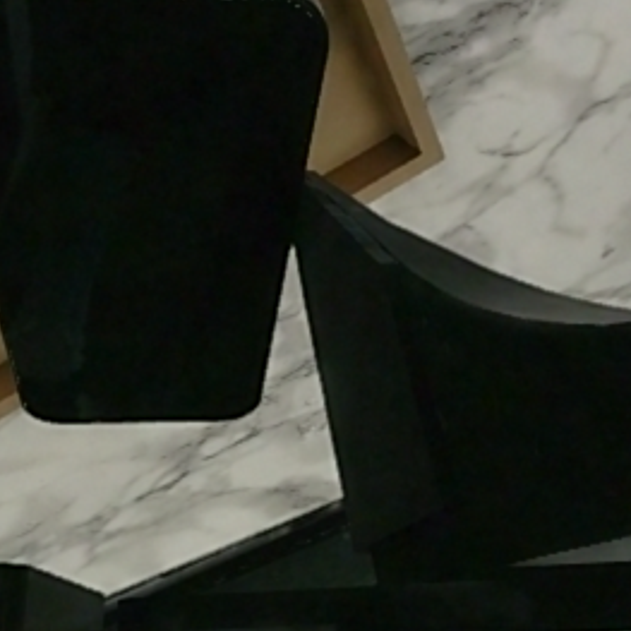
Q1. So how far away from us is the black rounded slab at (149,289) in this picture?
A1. Approximately 15.6 cm

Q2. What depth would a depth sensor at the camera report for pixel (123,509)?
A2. Approximately 36.1 cm

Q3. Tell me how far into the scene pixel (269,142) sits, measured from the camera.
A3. Approximately 12.4 cm

